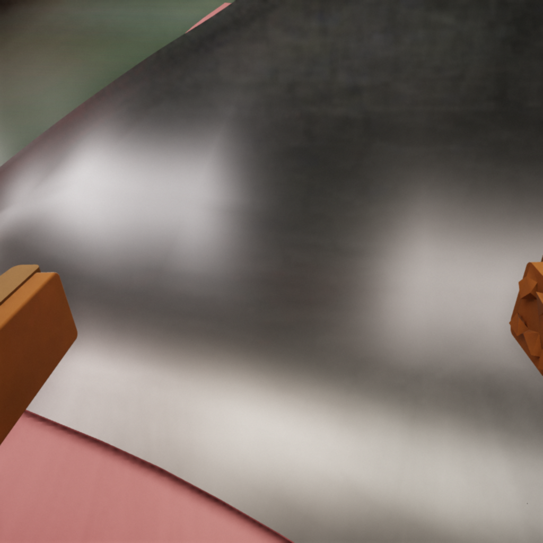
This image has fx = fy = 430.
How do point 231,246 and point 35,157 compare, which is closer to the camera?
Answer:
Going with point 231,246.
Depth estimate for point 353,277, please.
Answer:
Its depth is about 10 centimetres.
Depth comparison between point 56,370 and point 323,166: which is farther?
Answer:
The farther one is point 323,166.
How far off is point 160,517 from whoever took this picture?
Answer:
It's about 7 centimetres away.
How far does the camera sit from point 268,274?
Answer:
10 centimetres.
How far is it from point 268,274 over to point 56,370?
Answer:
~5 centimetres
